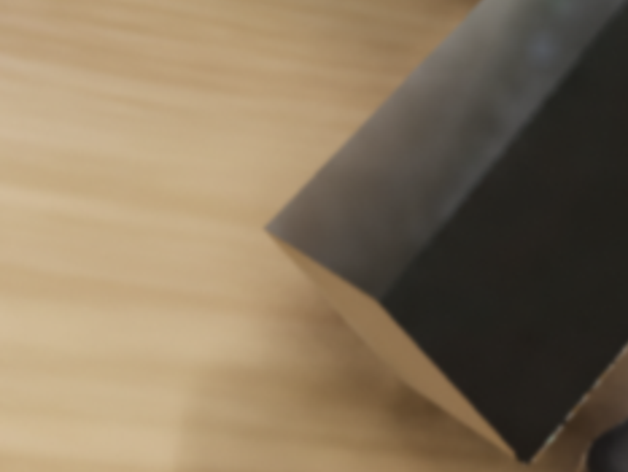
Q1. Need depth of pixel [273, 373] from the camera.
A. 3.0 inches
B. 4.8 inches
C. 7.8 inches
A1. C

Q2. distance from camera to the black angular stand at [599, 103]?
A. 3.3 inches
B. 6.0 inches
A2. B

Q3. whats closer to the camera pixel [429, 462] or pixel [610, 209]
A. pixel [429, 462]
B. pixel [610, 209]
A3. B

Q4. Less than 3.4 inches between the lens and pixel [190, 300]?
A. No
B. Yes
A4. A

